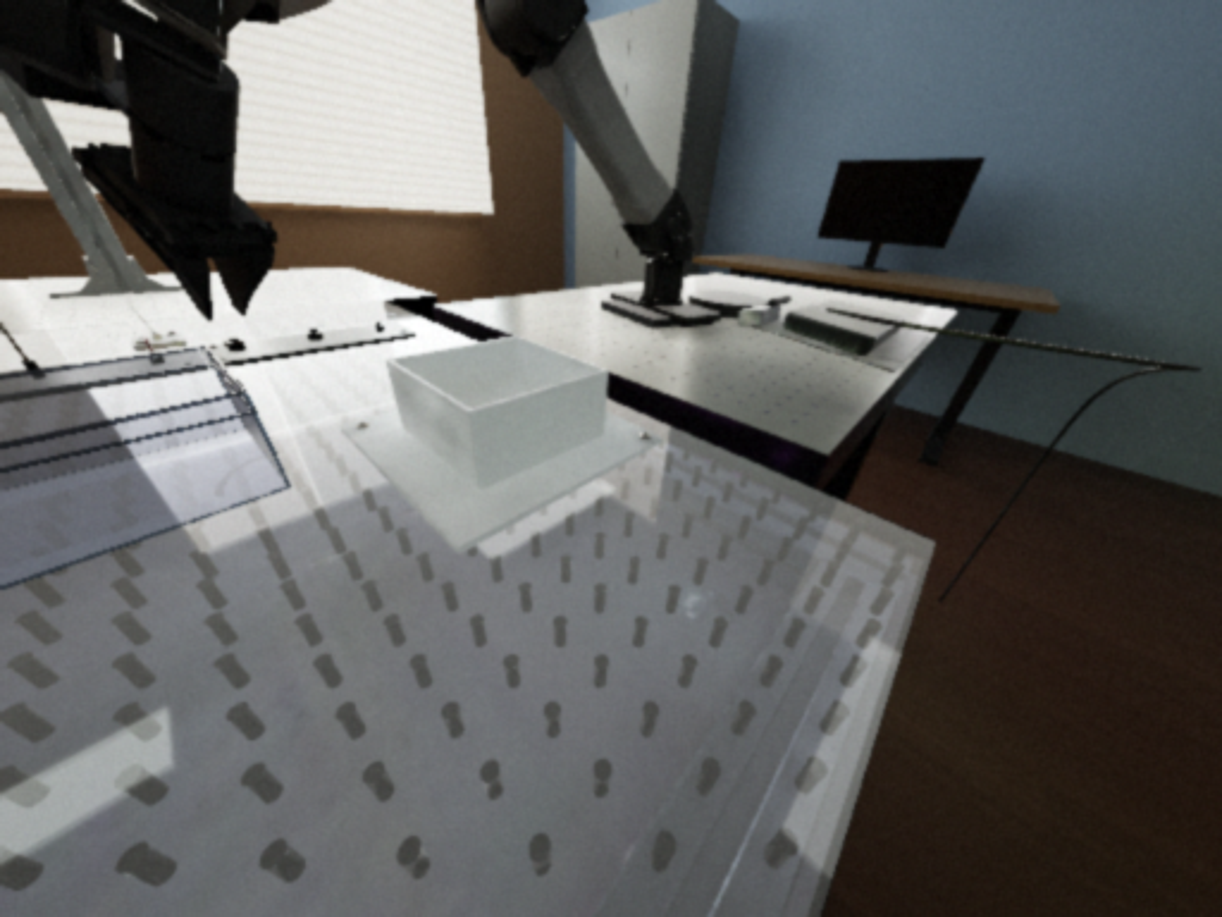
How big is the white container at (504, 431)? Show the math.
Physical size ≈ 15.6 cm
Opposite edges: (386, 477), (593, 363)
Size in pixels = √((593 − 386)² + (477 − 363)²) = 236 px
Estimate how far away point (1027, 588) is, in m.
1.214
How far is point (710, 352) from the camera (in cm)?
48.7
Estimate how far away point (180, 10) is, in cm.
24.7
